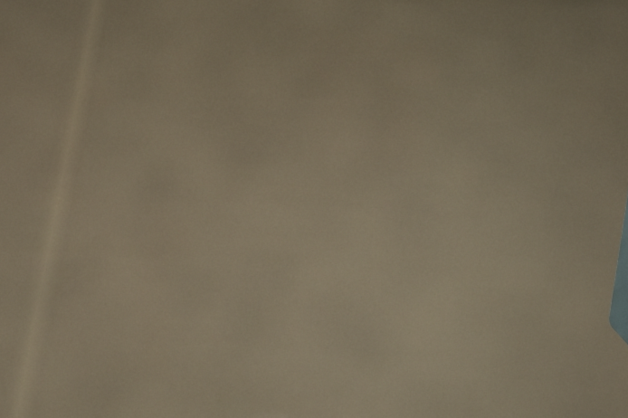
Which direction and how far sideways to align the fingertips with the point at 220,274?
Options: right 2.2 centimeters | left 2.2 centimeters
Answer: left 2.2 centimeters
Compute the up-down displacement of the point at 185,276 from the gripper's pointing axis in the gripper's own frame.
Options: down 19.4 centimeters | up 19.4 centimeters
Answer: down 19.4 centimeters
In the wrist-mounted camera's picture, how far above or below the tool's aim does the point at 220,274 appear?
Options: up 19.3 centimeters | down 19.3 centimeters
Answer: down 19.3 centimeters
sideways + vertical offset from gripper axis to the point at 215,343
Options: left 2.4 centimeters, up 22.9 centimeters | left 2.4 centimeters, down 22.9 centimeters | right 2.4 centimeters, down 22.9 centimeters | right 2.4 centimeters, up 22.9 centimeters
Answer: left 2.4 centimeters, down 22.9 centimeters
